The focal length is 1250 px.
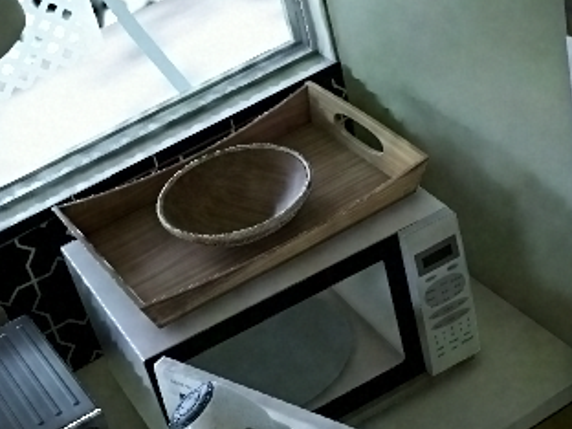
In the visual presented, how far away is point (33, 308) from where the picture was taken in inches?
85.39

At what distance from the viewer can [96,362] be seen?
227.6 centimetres

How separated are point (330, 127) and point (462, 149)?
0.231 metres

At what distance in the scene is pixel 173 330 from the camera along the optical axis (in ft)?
5.908

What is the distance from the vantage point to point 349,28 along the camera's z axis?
219.8 centimetres

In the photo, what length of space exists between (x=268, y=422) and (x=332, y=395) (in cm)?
56.9

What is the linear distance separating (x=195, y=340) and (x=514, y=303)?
0.628m

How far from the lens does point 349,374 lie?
6.572ft

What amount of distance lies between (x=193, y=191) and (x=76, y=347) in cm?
42.5

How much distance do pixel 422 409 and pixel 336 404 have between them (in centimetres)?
14.1

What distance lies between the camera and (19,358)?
191.0 cm

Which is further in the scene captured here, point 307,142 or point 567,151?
point 307,142

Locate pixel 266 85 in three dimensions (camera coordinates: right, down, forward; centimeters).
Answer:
(-3.5, -23.4, 228.5)

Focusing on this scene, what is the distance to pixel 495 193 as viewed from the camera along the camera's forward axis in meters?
2.010

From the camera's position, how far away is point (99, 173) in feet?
7.091

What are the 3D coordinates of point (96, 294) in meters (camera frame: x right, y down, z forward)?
(-0.292, 0.123, 1.920)

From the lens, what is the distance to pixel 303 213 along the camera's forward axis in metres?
1.960

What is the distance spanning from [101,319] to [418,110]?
24.88 inches

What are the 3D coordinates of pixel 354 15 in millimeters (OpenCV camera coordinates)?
(117, -339, 2156)
